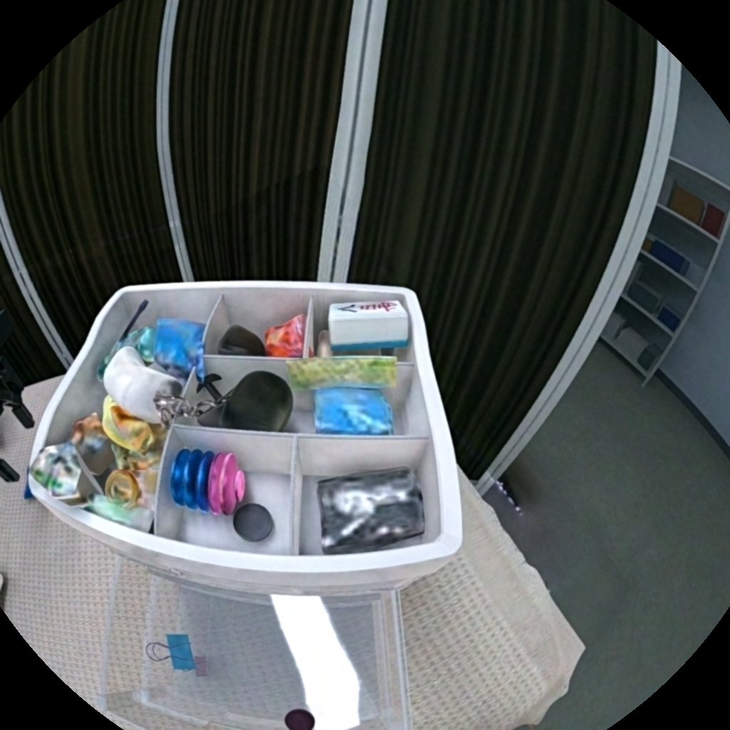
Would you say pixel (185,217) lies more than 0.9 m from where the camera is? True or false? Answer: False
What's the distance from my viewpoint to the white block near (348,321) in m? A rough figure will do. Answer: It's 0.16 m away.
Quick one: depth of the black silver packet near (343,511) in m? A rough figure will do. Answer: About 0.12 m from the camera.
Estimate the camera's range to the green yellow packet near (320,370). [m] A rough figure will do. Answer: Around 0.15 m.
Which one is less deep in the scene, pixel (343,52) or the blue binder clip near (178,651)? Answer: The blue binder clip near (178,651) is closest.
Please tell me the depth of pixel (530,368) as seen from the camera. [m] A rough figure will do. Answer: It's 0.66 m away.
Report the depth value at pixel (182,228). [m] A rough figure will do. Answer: 0.67 m or so.
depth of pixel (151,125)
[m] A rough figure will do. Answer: Looks like 0.45 m.
